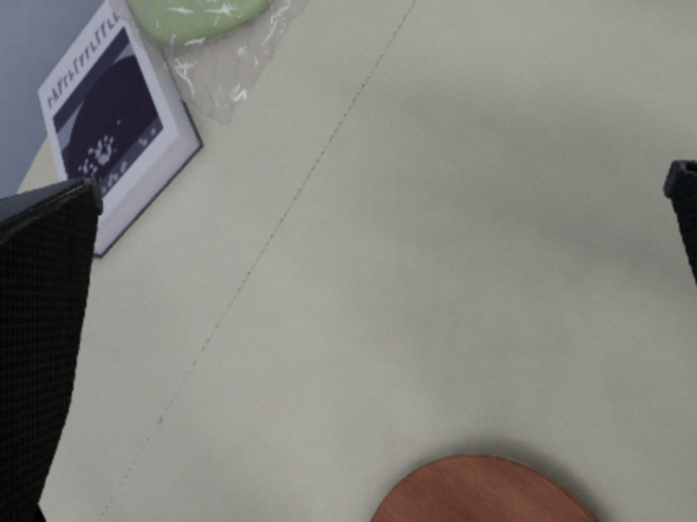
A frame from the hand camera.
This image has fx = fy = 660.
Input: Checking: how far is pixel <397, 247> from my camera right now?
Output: 41.4 centimeters
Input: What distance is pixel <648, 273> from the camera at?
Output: 32.2 centimeters
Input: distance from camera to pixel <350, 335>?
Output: 41.8 centimeters
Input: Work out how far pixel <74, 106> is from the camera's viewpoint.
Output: 66.1 centimeters
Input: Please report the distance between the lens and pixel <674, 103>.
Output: 33.5 centimeters
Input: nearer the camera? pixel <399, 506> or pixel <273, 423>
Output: pixel <399, 506>
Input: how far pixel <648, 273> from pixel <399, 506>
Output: 17.4 centimeters
